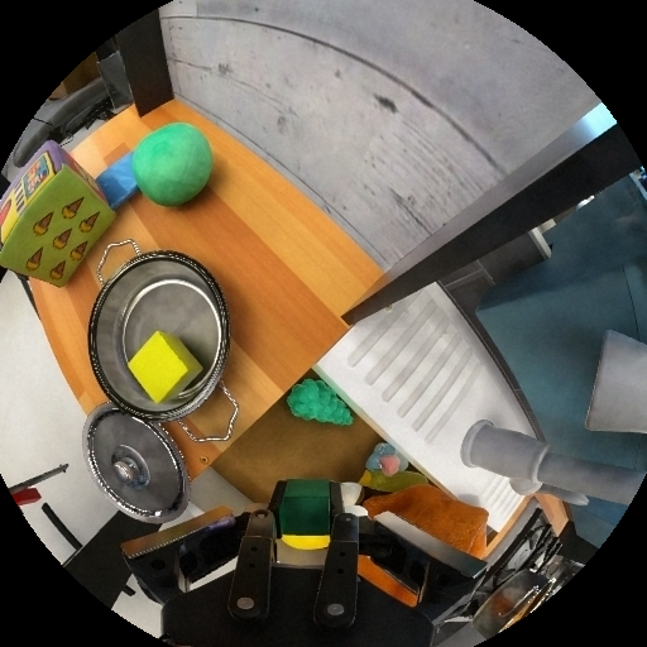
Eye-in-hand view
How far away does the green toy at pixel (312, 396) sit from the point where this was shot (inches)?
8.6 inches
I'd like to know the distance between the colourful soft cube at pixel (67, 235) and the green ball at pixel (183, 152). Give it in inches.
4.3 inches
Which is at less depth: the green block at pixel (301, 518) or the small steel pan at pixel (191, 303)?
the green block
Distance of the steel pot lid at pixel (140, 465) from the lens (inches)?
4.7 inches
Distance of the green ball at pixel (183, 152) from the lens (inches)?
4.3 inches
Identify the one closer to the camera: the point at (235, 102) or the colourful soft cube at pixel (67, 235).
the colourful soft cube at pixel (67, 235)
